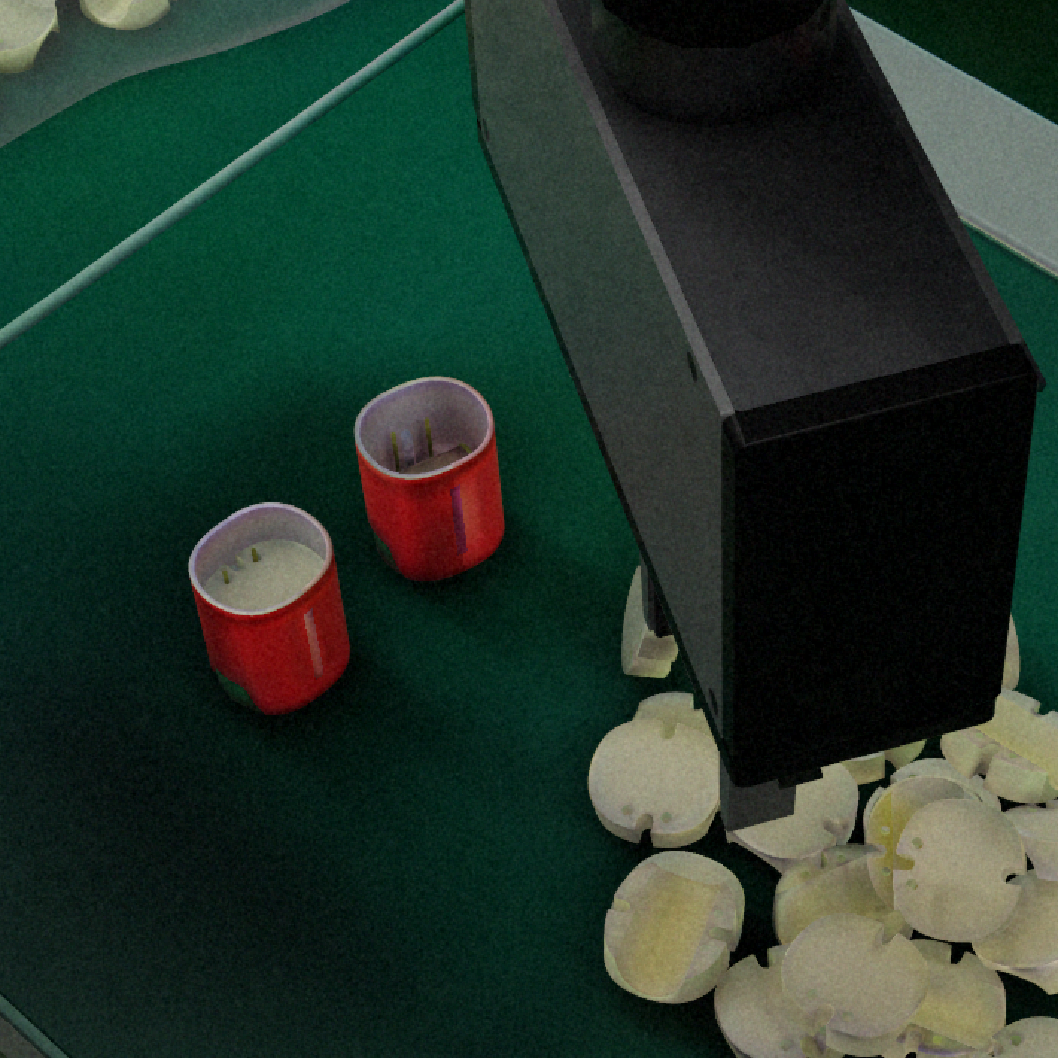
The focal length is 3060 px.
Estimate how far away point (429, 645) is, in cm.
66.7
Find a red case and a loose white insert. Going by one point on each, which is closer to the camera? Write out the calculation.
Red case: pixel (423, 501), depth ≈ 65.7 cm
Loose white insert: pixel (868, 982), depth ≈ 58.9 cm
Comparison: 58.9 < 65.7
Closer to the camera: loose white insert
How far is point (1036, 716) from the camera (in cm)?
63.6
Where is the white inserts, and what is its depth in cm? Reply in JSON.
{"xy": [18, 32], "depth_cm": 79.1}
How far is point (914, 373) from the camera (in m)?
0.416
